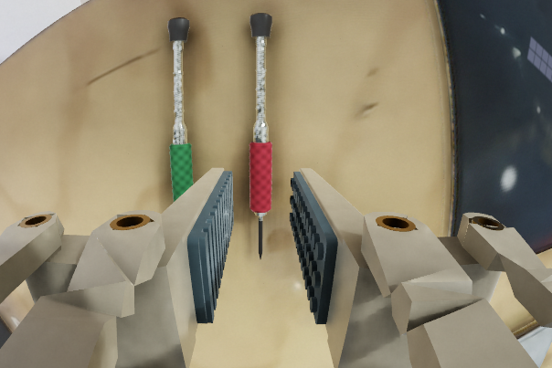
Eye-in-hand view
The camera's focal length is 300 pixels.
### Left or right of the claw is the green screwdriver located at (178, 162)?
left

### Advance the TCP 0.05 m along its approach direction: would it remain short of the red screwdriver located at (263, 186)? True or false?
false

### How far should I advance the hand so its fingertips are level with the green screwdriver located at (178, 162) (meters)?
0.024 m

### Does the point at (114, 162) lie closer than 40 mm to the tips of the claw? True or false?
false

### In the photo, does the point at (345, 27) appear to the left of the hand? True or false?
false

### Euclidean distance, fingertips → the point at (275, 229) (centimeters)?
4.3 cm

